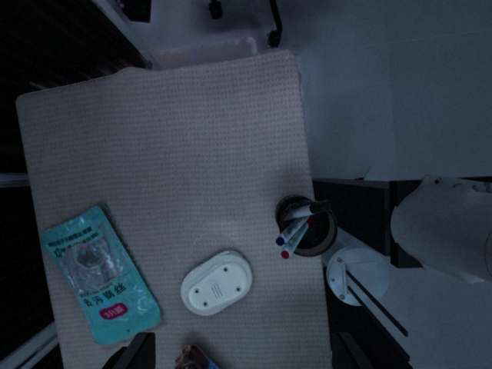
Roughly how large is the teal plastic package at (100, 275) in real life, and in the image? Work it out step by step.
Physical size ≈ 27.9 cm
Edge pixels: (71, 219), (132, 335)
Size in the image = √((132 - 71)² + (335 - 219)²) = 131 px
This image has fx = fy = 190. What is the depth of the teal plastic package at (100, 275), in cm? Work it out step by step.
Distance from the camera = focal length × physical size / size in the image = 190 × 27.9 / 131 = 40.5 cm
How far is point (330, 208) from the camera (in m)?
0.263
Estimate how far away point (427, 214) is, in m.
0.318
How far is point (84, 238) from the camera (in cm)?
38.8
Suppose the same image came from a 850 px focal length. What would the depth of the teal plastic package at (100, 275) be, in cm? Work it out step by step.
Distance from the camera = focal length × physical size / size in the image = 850 × 27.9 / 131 = 181.0 cm
